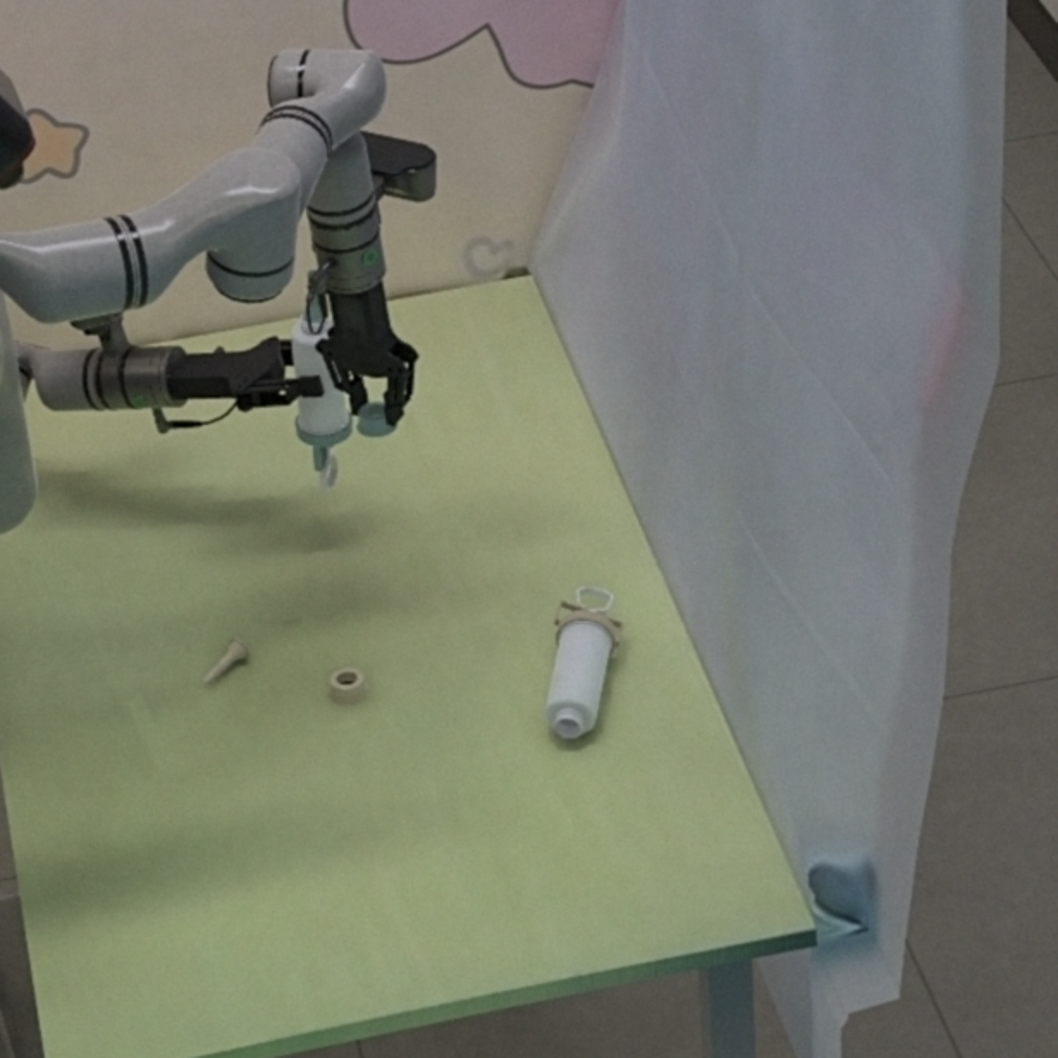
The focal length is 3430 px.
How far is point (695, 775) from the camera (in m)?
2.81
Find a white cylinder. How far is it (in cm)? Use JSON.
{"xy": [577, 695], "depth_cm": 283.8}
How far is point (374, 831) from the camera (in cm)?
278.5
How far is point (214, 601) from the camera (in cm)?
305.6
